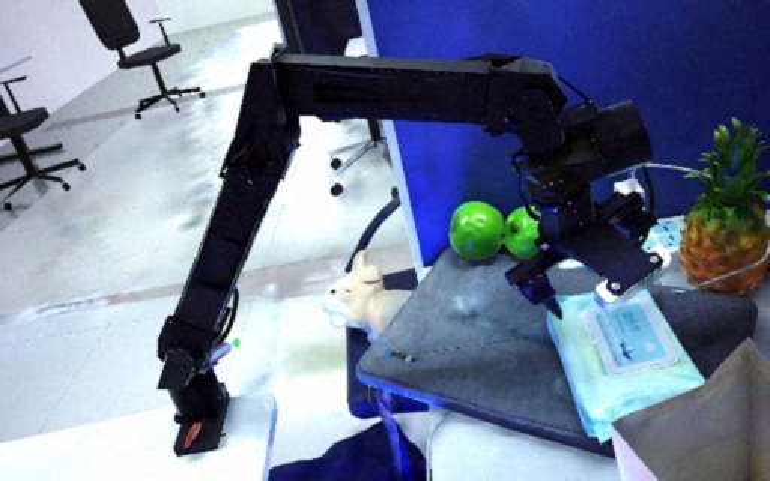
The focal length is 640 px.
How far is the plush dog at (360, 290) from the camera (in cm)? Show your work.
True span ≈ 14.0 cm
Edge pixels: (345, 325), (372, 264)
Apparent span = √((372 - 345)² + (325 - 264)²) = 67 px
Depth = focal length · true span / apparent span = 640 · 14.0 / 67 = 133.7 cm
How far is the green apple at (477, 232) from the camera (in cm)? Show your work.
True span ≈ 8.0 cm
Edge pixels: (477, 201), (477, 258)
Apparent span = 258 - 201 = 57 px
Depth = focal length · true span / apparent span = 640 · 8.0 / 57 = 89.8 cm
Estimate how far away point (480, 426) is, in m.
0.701
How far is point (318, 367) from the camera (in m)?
2.047
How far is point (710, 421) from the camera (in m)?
0.366
